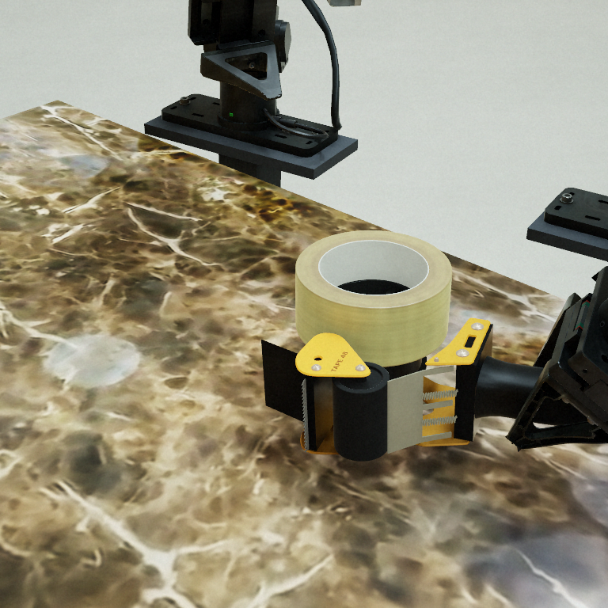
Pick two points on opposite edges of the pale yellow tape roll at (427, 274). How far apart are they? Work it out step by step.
Actual span ≈ 10.7 cm
Opposite edges: (295, 298), (450, 298)
Apparent span = 450 - 295 = 155 px
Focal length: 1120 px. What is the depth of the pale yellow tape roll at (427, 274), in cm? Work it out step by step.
Distance from the camera = focal length × actual span / apparent span = 1120 × 10.7 / 155 = 77.3 cm
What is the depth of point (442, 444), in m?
0.742
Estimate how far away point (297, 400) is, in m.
0.761
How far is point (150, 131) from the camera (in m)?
1.258
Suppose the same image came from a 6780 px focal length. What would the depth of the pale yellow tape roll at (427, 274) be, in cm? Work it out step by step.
Distance from the camera = focal length × actual span / apparent span = 6780 × 10.7 / 155 = 468.0 cm
